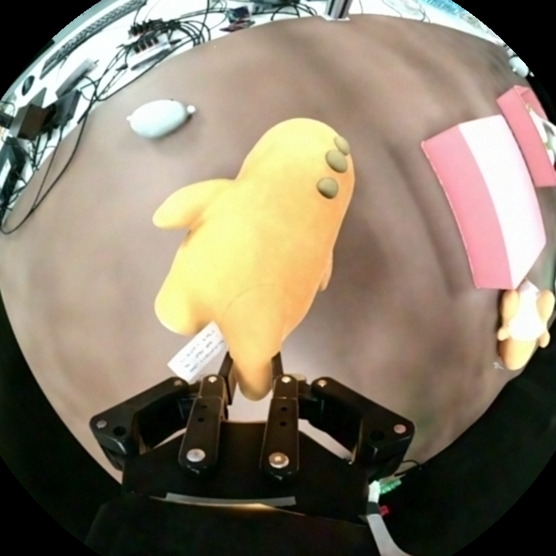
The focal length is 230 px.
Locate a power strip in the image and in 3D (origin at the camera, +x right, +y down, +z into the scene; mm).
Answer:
[137, 62], at (-295, -454, 251)

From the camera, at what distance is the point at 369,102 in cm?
30.3

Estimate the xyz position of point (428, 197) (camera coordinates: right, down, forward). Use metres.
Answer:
(0.269, -0.145, 0.326)

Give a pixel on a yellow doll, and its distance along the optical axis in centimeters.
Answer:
(287, 230), 15.3 centimeters

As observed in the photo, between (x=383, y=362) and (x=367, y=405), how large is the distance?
32.4 centimetres

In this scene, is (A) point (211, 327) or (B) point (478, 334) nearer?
(A) point (211, 327)

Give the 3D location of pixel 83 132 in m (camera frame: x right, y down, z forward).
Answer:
(-0.411, -0.308, 0.279)

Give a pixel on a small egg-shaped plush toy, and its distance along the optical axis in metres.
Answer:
(163, 111), 0.239 metres

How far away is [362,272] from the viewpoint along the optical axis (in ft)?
1.096

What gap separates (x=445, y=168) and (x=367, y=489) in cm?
44.9

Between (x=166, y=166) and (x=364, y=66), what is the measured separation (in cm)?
43.5

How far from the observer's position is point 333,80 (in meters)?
0.295

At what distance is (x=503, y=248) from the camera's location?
24.5cm

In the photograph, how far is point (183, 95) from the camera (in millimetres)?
287

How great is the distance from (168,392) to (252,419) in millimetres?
332

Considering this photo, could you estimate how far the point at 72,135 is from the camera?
0.276 meters

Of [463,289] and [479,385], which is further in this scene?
[479,385]

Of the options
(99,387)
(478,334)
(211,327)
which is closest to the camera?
(211,327)

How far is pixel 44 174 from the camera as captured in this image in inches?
11.03

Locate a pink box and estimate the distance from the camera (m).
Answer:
(508, 209), 0.231 m

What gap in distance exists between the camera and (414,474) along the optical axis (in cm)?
38.8
